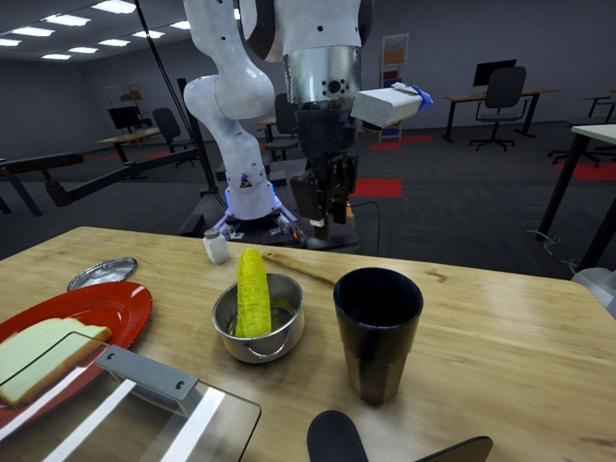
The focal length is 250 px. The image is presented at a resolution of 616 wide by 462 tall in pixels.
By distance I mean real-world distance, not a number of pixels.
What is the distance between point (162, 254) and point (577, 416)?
705 millimetres

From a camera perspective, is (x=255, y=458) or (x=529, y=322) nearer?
(x=255, y=458)

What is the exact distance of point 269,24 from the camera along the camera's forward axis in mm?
271

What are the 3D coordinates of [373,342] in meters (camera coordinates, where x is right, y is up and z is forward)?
(0.053, -0.090, 0.201)

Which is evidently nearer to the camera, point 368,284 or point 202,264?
point 368,284

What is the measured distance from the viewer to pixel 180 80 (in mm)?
1025

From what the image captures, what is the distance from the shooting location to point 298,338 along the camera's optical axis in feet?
1.085

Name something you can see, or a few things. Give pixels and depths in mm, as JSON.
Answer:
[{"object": "black cup", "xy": [373, 319], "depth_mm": 278}, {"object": "white shaker", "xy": [219, 246], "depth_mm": 516}, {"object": "wooden slotted spatula", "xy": [309, 268], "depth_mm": 463}]

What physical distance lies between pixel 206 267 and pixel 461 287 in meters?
0.471

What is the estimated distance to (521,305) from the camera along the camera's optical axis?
1.180ft

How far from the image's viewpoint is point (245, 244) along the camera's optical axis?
1.926 ft

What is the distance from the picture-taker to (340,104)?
280 mm

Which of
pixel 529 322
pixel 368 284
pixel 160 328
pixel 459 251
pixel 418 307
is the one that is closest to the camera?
pixel 418 307

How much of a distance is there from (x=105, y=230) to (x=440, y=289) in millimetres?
892

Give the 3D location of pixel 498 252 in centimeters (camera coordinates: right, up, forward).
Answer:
(134.6, -15.5, 176.2)

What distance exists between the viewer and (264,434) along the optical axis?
0.249 metres

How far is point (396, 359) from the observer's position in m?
0.215

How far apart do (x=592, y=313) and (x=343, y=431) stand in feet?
1.229
